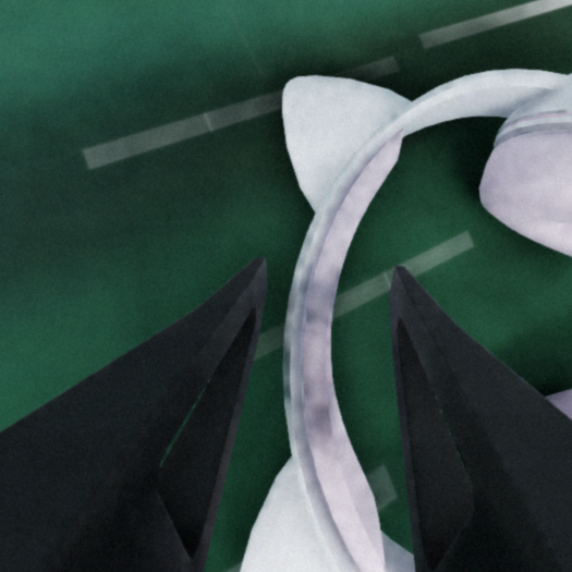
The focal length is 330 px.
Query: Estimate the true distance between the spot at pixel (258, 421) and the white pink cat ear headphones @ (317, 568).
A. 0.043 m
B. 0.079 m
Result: A.
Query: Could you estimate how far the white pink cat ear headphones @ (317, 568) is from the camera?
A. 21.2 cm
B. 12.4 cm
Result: B.
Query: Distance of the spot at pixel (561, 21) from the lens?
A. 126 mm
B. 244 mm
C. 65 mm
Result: A.
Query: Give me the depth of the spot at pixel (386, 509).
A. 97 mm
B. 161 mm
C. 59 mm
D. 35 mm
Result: B.
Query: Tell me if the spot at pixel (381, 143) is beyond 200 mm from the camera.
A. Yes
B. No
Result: B.
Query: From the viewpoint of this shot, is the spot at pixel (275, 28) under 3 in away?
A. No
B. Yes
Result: A.
